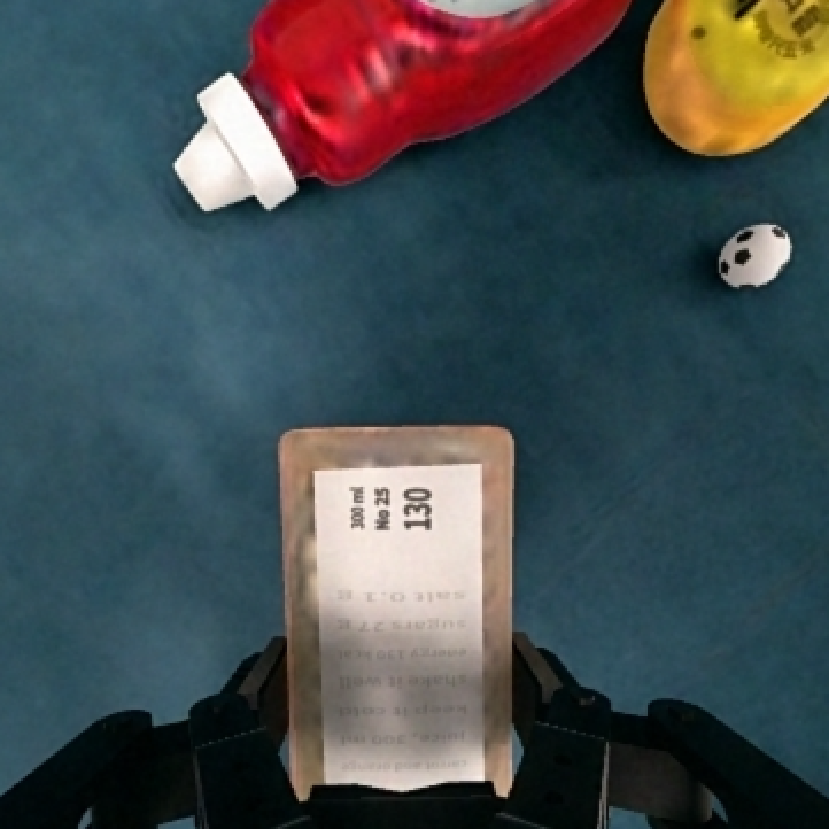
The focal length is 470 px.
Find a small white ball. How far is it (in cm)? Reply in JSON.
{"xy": [754, 253], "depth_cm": 18.0}
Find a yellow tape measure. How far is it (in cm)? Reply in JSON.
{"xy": [749, 17], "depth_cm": 15.9}
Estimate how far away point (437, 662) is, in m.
0.118
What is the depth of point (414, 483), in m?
0.114
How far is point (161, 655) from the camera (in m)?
0.208
